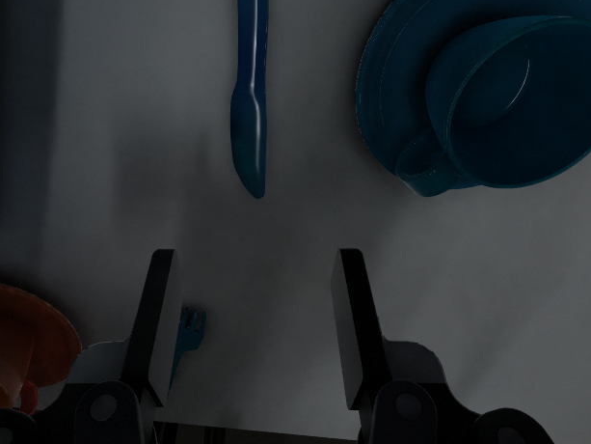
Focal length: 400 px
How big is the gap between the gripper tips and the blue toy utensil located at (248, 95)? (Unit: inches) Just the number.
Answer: 3.3
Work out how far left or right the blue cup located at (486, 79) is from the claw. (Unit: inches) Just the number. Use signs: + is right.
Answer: 3.7
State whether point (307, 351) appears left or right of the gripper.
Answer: right
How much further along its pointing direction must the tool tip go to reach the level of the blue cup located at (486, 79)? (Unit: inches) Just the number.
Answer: 3.2
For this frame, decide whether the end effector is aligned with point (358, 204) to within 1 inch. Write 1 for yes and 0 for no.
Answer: 0
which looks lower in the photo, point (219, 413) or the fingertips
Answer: point (219, 413)
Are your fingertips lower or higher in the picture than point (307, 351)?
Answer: higher
